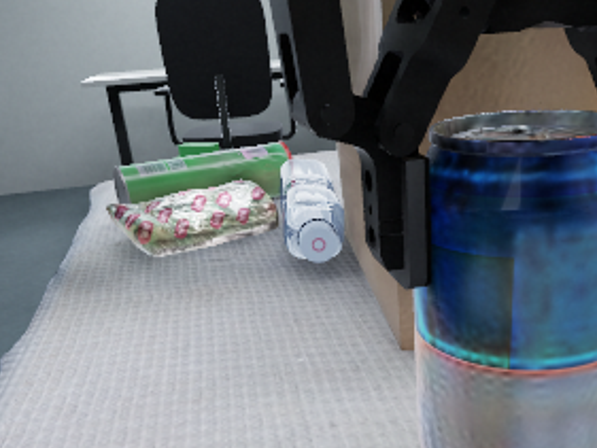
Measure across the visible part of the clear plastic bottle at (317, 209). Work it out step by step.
Physical size: about 5.8 cm
Edges: (280, 209), (343, 209)
Size in pixels = 343 - 280 = 63 px
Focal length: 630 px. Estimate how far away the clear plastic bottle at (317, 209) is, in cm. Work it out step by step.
Depth = focal length * physical size / size in pixels = 630 * 5.8 / 63 = 58.0 cm
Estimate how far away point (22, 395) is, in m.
0.378
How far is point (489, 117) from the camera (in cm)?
20.0
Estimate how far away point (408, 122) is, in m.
0.157
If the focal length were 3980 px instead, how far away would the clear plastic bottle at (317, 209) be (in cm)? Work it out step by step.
Depth = focal length * physical size / size in pixels = 3980 * 5.8 / 63 = 366.4 cm
